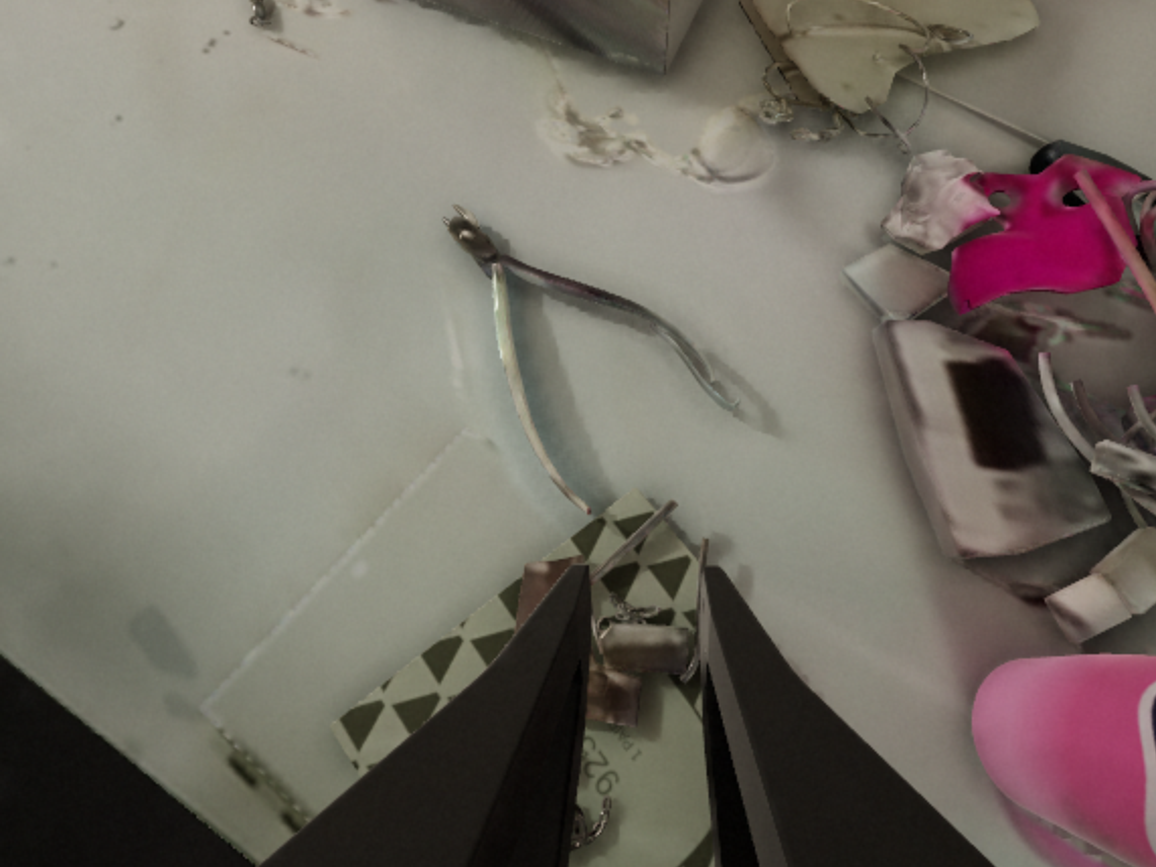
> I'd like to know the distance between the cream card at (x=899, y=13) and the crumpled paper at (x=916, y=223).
The cream card at (x=899, y=13) and the crumpled paper at (x=916, y=223) are 3.0 inches apart.
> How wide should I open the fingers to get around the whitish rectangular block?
The span of the whitish rectangular block from edge to edge is 1.6 inches.
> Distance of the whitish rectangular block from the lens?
The image puts the whitish rectangular block at a depth of 7.1 inches.
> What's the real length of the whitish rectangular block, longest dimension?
Based on the photo, the length of the whitish rectangular block is estimated at 2.5 inches.
